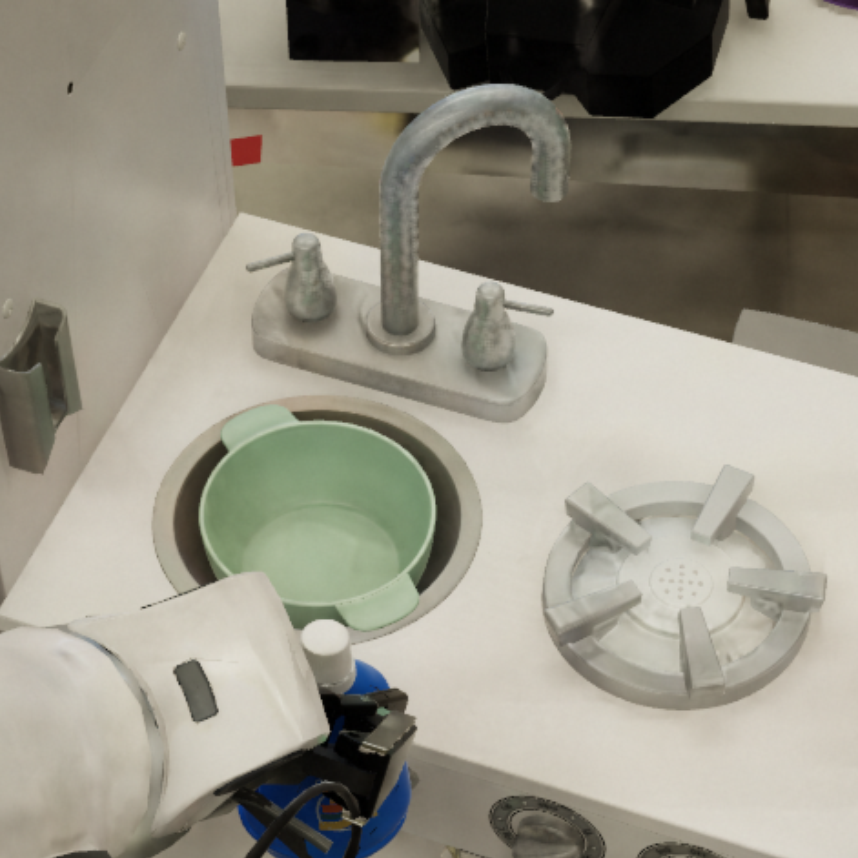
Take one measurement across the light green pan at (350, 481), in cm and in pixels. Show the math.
Real size ≈ 12.1 cm
Edges: (202, 495), (429, 553)
Apparent size = √((429 − 202)² + (553 − 495)²) = 234 px
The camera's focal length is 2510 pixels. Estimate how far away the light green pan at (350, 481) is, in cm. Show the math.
Distance = focal length × real size / apparent size = 2510 × 12.1 / 234 = 129.8 cm
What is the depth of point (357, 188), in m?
2.663
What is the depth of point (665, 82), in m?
1.776
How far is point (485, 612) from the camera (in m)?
1.227
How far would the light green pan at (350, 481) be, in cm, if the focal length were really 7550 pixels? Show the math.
Distance = focal length × real size / apparent size = 7550 × 12.1 / 234 = 390.4 cm
